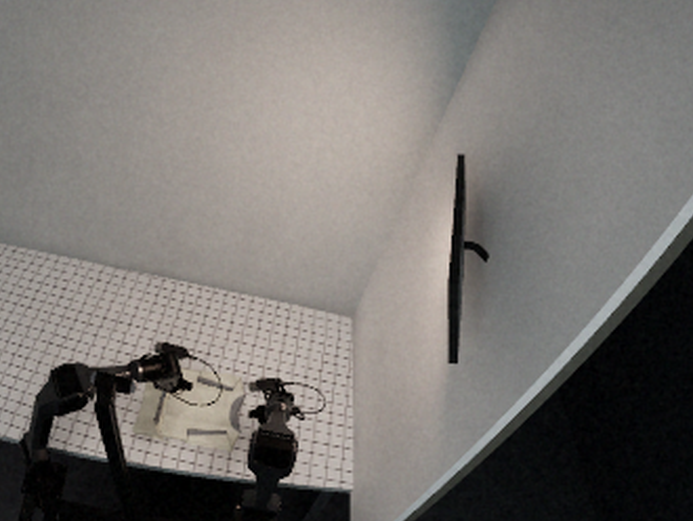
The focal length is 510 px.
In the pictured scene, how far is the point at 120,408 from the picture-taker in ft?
4.498

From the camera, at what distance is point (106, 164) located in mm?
1483

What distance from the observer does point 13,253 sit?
1670mm

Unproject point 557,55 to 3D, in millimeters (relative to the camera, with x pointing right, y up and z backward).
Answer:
(369, 374, -800)

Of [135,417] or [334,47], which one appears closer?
[334,47]

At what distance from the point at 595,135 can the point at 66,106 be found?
141.6 cm

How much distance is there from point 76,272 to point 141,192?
445mm

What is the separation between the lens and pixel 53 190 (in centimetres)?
153.6

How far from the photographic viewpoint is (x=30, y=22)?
3.777 ft

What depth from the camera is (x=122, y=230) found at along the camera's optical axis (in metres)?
1.657

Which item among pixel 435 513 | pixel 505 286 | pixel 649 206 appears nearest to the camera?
pixel 649 206

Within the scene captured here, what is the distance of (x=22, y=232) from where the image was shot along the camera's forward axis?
165.0cm

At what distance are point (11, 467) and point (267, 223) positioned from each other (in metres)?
1.558

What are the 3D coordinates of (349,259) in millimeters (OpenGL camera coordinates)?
(11, 4, -1739)

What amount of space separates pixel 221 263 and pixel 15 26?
3.507ft

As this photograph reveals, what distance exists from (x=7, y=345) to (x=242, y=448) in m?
0.863

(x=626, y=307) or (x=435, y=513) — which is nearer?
(x=626, y=307)

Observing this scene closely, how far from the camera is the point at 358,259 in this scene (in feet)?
5.705

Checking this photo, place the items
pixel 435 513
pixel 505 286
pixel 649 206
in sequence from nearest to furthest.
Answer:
pixel 649 206 → pixel 505 286 → pixel 435 513

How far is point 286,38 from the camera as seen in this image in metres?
1.242

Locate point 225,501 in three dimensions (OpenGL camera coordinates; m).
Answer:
(-0.529, -1.020, -1.953)

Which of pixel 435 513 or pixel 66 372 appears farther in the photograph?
pixel 435 513

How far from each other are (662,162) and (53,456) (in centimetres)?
233.3
